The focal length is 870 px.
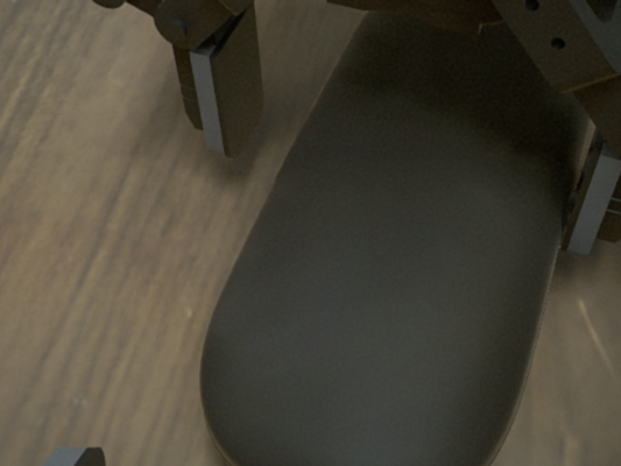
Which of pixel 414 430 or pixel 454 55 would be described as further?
pixel 454 55

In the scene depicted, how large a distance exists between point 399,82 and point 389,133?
0.018 m

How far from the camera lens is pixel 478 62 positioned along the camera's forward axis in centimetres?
22.2

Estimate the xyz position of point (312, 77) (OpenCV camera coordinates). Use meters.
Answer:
(0.001, -0.049, 0.272)

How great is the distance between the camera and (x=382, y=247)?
0.189 meters

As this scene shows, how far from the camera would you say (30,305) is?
0.742 feet

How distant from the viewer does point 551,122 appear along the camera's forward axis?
0.690 feet

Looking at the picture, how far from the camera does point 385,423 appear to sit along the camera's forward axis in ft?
0.556

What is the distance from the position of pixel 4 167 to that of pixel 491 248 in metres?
0.146

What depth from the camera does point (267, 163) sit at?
25.2cm

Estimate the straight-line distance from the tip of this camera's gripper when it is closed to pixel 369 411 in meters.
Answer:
0.024

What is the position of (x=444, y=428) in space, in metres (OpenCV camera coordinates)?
(0.026, 0.038, 0.169)

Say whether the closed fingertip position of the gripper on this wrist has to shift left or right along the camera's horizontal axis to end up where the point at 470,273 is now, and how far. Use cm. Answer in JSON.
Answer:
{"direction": "right", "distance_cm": 2.5}

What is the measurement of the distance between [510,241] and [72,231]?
12.0 cm

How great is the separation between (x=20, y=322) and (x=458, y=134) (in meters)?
0.120

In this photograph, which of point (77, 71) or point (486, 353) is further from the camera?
point (77, 71)

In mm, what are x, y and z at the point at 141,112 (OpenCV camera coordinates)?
(-51, -37, 266)

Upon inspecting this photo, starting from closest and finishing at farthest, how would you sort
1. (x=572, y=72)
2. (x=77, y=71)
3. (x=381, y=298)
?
(x=572, y=72) → (x=381, y=298) → (x=77, y=71)

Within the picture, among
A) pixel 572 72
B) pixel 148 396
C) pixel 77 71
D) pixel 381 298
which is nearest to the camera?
pixel 572 72

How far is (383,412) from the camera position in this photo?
0.170m

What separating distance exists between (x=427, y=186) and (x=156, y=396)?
3.20 inches

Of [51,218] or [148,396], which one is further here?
[51,218]

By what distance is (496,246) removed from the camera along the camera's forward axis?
18.8 centimetres

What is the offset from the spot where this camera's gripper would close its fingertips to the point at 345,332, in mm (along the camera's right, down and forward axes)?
(-2, -23, 30)

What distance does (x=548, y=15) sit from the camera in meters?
0.149

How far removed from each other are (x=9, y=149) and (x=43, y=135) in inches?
0.41
